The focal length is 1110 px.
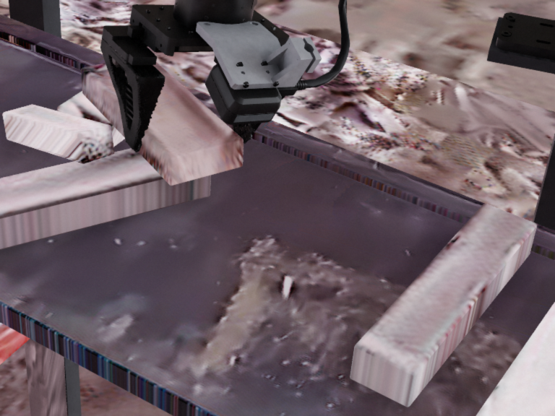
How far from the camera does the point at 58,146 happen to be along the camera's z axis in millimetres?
857

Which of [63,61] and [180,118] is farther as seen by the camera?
[63,61]

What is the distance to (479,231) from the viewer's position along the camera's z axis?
811 millimetres

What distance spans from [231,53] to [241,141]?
0.349 ft

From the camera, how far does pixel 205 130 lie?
2.780 feet

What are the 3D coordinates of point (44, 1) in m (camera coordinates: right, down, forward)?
(-0.261, -0.232, 1.242)

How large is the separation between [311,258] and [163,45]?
0.628 ft

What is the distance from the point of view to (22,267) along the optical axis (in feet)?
2.597

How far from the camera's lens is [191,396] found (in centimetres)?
70.0

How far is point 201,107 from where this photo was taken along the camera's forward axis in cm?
87.9

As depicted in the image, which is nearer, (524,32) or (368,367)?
(368,367)

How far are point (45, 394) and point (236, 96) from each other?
80.1 cm

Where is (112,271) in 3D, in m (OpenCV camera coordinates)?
(-0.118, 0.046, 0.794)

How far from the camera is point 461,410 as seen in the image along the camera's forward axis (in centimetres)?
70.7

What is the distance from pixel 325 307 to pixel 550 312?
0.504ft

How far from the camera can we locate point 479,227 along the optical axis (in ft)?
2.673

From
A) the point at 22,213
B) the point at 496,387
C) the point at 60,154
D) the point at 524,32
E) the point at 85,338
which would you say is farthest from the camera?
the point at 524,32
